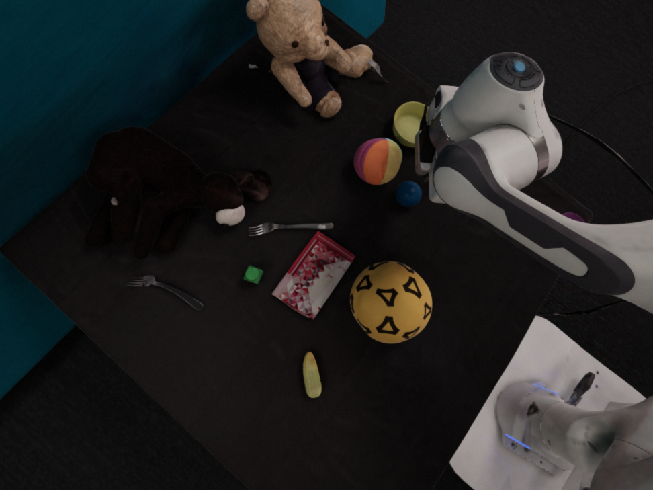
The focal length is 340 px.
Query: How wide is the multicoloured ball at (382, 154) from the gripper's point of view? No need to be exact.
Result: 11 cm
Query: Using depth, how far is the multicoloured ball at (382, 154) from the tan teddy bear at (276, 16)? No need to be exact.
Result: 35 cm
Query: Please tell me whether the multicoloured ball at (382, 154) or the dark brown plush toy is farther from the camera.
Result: the multicoloured ball
